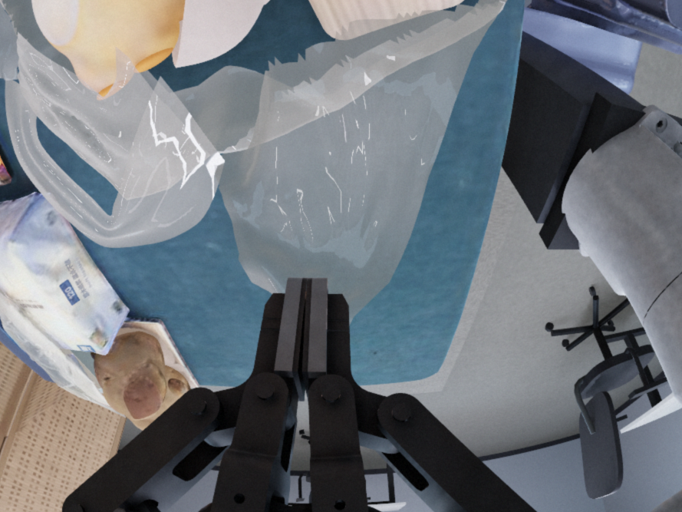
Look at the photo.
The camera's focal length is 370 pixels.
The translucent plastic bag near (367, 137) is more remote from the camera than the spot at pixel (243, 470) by 0.092 metres.
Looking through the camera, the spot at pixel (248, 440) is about 0.082 metres away.
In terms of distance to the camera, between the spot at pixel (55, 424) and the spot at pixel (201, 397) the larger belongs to the spot at pixel (55, 424).
